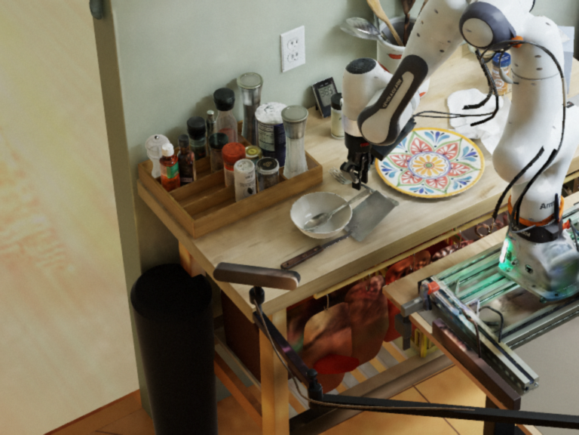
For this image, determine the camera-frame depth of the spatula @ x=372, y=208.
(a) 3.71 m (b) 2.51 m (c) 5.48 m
(a)
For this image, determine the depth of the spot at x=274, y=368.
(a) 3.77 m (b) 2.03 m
(a)
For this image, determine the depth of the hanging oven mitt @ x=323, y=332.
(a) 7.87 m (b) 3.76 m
(b)
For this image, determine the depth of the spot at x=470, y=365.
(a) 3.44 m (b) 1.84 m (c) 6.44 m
(a)
